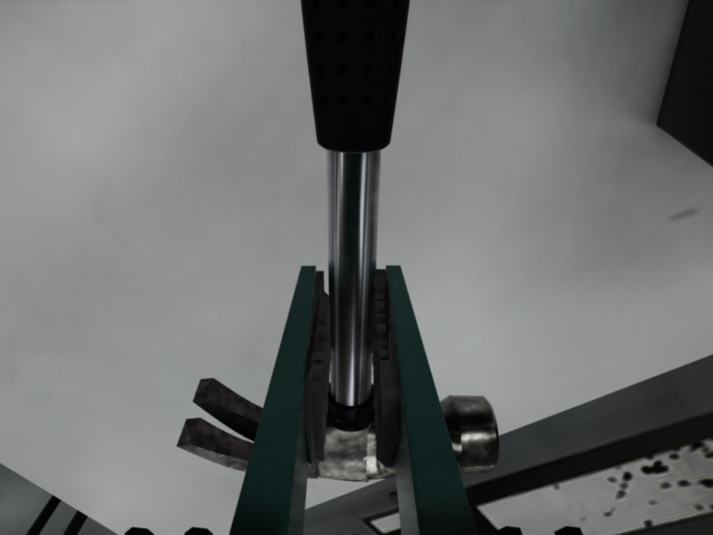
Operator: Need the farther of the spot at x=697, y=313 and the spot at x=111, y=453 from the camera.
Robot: the spot at x=111, y=453
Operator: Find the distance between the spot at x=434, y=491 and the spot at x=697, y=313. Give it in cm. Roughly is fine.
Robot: 40 cm
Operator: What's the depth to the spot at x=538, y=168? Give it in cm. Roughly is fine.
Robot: 32 cm
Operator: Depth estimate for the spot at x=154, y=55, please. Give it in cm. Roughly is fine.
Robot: 30 cm
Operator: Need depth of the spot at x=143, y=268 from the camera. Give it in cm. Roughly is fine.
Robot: 40 cm
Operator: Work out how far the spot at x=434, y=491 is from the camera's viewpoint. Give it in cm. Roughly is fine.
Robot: 7 cm
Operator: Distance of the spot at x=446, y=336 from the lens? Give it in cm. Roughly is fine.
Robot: 41 cm
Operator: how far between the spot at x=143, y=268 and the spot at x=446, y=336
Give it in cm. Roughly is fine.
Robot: 27 cm
